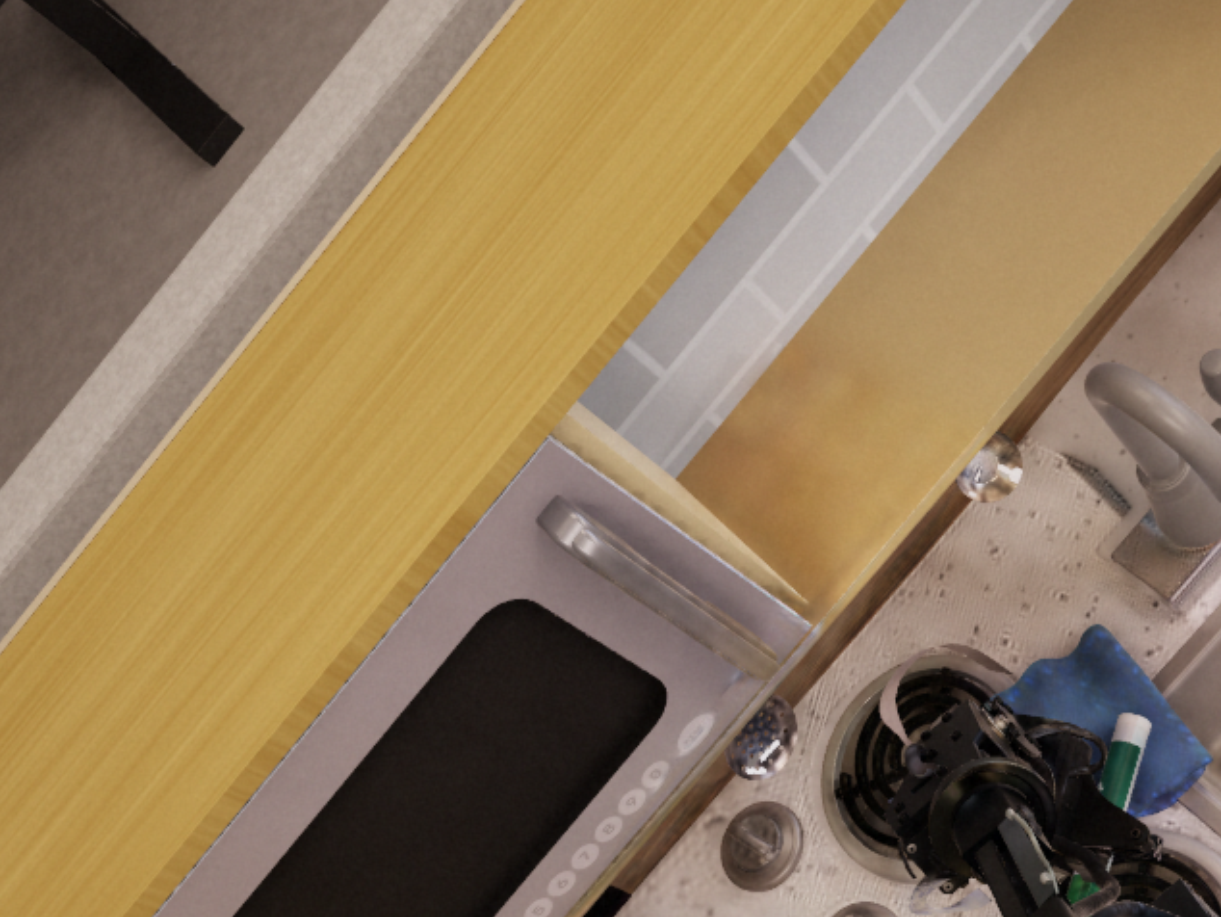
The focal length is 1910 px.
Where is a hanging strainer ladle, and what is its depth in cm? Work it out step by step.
Position in the image: (779, 758)
Edge pixels: (738, 776), (793, 711)
Apparent size = √((793 − 738)² + (776 − 711)²) = 85 px
Physical size ≈ 4.9 cm
Depth = focal length × physical size / apparent size = 1910 × 4.9 / 85 = 110.1 cm
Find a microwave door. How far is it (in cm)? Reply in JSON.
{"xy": [495, 667], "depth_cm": 75.5}
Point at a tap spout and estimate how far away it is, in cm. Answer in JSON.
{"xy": [1143, 432], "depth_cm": 93.8}
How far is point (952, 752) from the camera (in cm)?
76.8
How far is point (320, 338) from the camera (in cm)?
75.4
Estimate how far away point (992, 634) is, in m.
1.087
